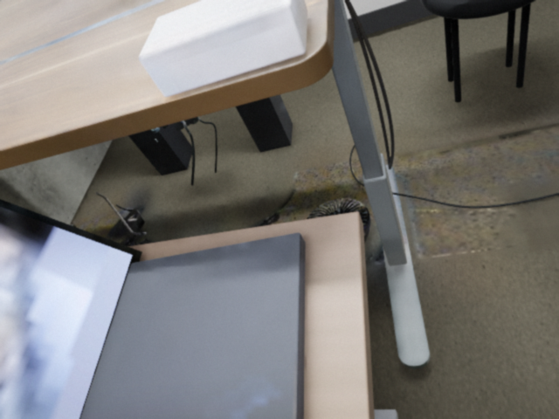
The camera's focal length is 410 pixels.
### Estimate depth: the spot at x=83, y=123.
around 16.2 in

### Now find how far the spot at x=83, y=123 is from the spot at x=62, y=209.
around 65.6 in

### distance camera the spot at x=284, y=151
around 66.7 in

### Estimate how far from the lens the spot at x=256, y=398 is.
around 13.0 in

### the spot at x=261, y=82 further from lens than the spot at x=62, y=209
Answer yes or no.
no

